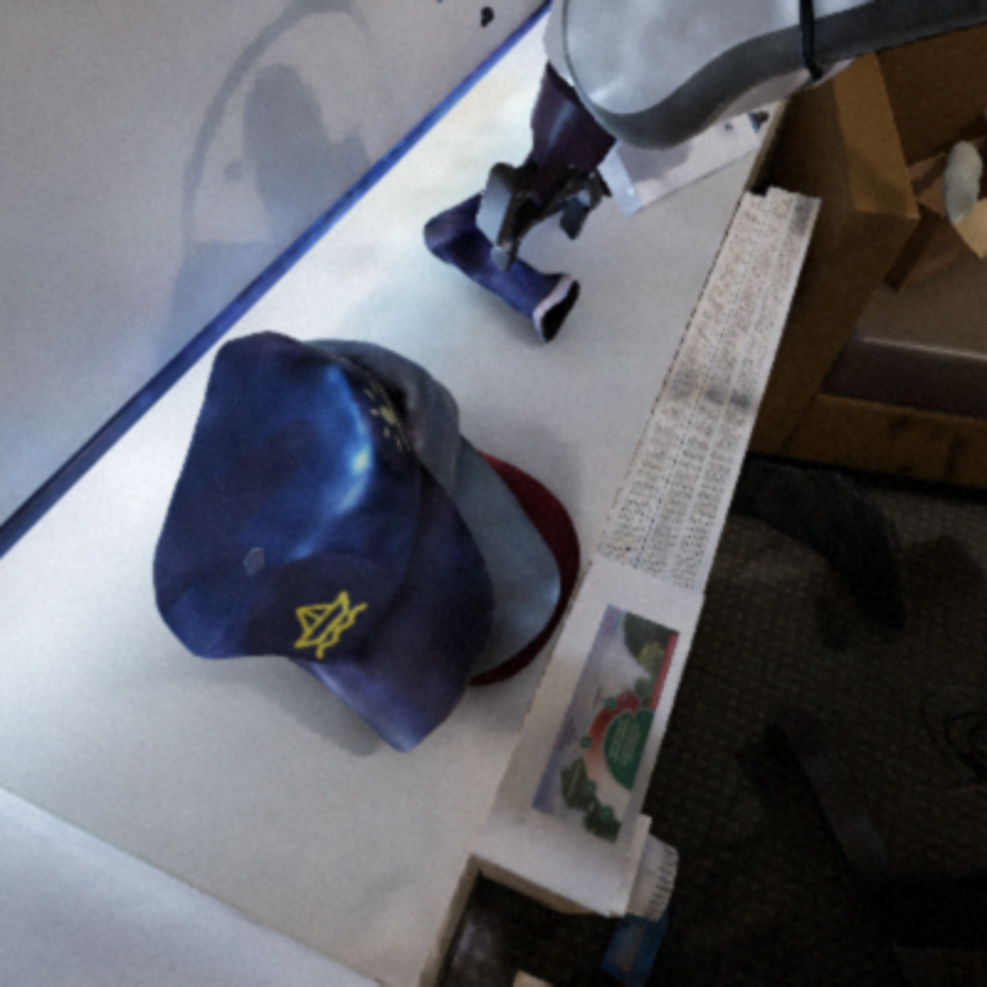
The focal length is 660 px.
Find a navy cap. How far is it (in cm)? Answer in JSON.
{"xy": [326, 499], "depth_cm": 35.0}
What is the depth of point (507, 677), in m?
0.454
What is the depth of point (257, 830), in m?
0.399
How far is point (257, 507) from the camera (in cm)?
36.6
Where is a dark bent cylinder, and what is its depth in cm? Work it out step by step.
Position in the image: (470, 257)
Endpoints: (444, 210), (564, 323)
Apparent size = √((564 − 444)² + (323 − 210)²) = 165 px
Real size ≈ 17.0 cm
Distance = focal length × real size / apparent size = 660 × 17.0 / 165 = 68.0 cm
